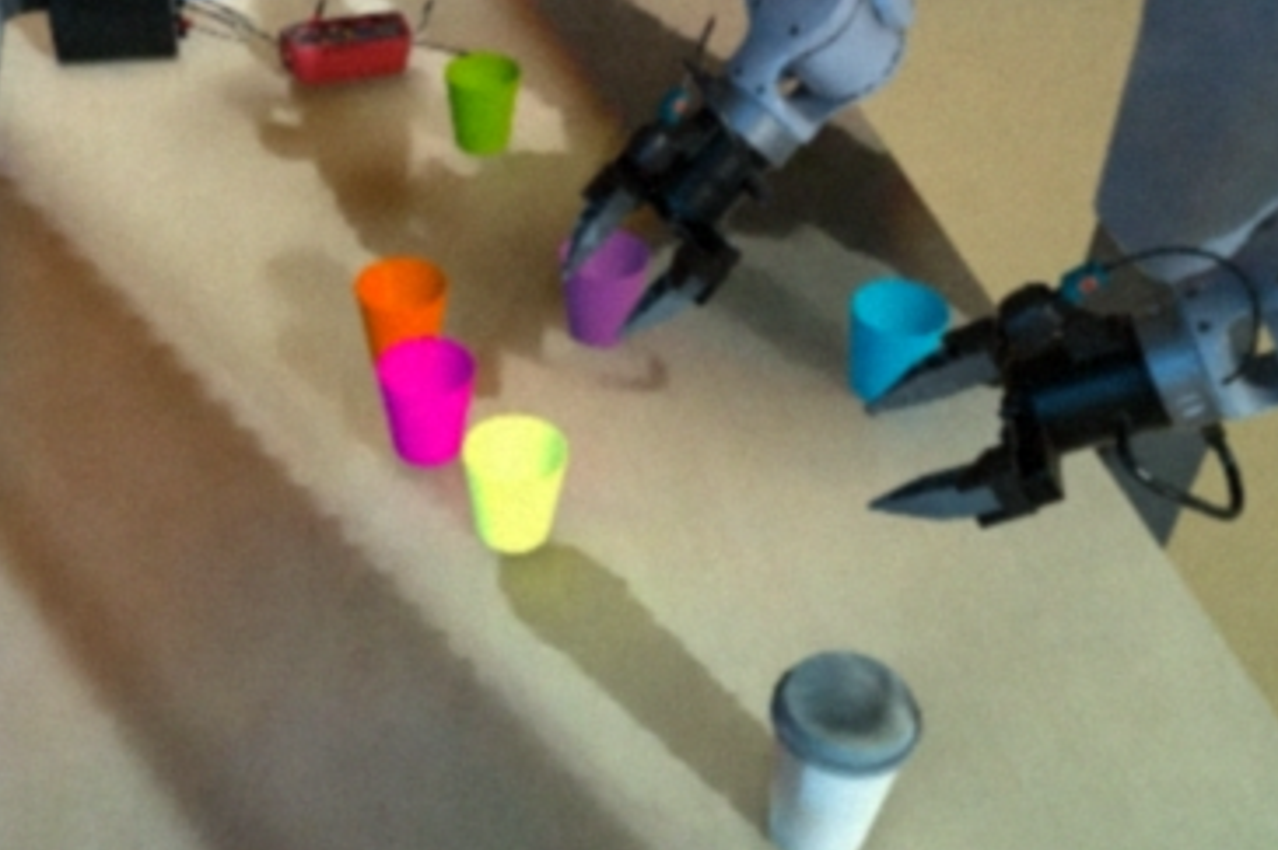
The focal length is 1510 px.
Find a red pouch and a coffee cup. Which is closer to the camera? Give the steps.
Red pouch: pixel (386, 47), depth ≈ 164.5 cm
Coffee cup: pixel (849, 725), depth ≈ 85.0 cm
Depths: 85.0 < 164.5
Closer: coffee cup
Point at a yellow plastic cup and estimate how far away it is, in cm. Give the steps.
Position in the image: (502, 459)
Opposite edges: (514, 416), (514, 552)
Span in pixels = 552 − 416 = 136 px
Physical span ≈ 10.2 cm
Depth = focal length × physical span / span in pixels = 1510 × 10.2 / 136 = 113.2 cm
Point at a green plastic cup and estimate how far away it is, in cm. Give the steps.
Position in the image: (481, 78)
Opposite edges: (483, 52), (483, 153)
Span in pixels = 153 − 52 = 101 px
Physical span ≈ 10.6 cm
Depth = focal length × physical span / span in pixels = 1510 × 10.6 / 101 = 158.5 cm
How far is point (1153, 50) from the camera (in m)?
1.104
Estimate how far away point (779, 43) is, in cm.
103.1
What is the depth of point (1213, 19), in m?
1.029
